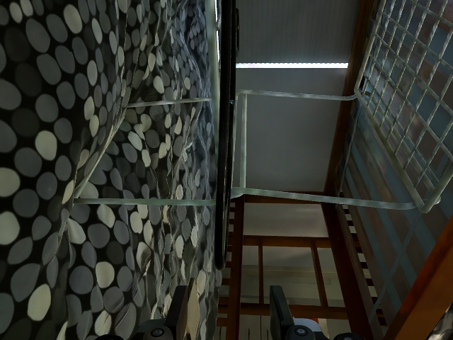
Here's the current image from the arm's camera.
| fingertip-to-spot at (x=116, y=289) lateral offset | left by 13.3 cm |
| the spot at (x=169, y=139) vertical offset from gripper line, tool frame | up by 6.0 cm |
| lateral correction for the spot at (x=119, y=126) | left |
| fingertips to the spot at (x=169, y=139) along approach axis | 43.1 cm |
| the spot at (x=116, y=289) forward offset from the fingertips along the gripper's pointing direction | 17.8 cm |
| the spot at (x=169, y=139) L/R of the jaws | left |
| tool tip to the spot at (x=119, y=126) along axis | 32.2 cm |
